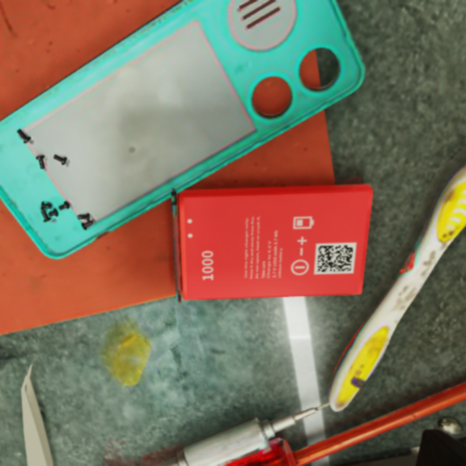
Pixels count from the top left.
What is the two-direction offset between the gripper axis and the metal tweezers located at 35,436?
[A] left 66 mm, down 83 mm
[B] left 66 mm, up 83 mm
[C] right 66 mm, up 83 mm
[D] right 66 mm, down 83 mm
A
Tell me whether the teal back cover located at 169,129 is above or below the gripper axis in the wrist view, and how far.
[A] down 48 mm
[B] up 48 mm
B
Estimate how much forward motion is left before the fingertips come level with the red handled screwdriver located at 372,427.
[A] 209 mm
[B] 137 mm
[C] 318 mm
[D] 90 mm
D
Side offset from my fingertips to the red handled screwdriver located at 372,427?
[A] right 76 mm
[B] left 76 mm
A
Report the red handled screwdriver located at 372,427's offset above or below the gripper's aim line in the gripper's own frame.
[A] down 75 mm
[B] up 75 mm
A
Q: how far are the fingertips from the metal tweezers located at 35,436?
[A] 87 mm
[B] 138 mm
B
